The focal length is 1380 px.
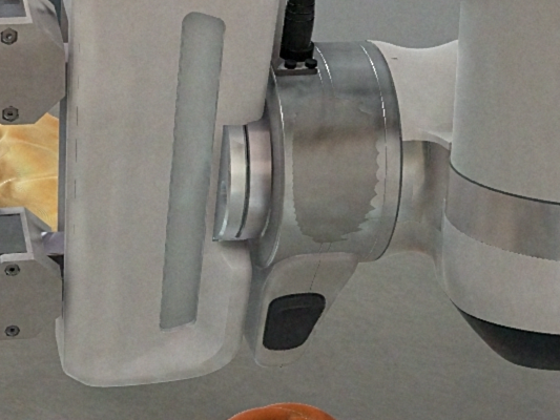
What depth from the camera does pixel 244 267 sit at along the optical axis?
54.7 cm

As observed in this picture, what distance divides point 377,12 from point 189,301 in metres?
1.241

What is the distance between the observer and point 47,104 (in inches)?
19.44

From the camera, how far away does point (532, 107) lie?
17.50 inches

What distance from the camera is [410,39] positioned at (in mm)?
1671

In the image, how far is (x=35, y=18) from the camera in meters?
0.481

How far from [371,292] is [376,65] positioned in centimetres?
37.9

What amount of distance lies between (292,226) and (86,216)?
0.079 meters

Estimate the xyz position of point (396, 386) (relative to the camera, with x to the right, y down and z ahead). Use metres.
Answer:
(0.069, 0.104, 0.813)

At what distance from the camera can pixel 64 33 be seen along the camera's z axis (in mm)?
513

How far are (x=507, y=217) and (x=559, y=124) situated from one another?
0.119 feet

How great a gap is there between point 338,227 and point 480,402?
342mm

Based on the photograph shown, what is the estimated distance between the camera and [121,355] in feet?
1.864

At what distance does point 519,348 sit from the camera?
477 millimetres

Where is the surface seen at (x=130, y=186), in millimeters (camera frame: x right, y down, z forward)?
(-57, -9, 523)

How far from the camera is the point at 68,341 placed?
0.559 meters

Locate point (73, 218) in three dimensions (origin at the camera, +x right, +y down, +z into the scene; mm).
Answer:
(-79, 3, 526)

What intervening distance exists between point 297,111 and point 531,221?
4.07 inches
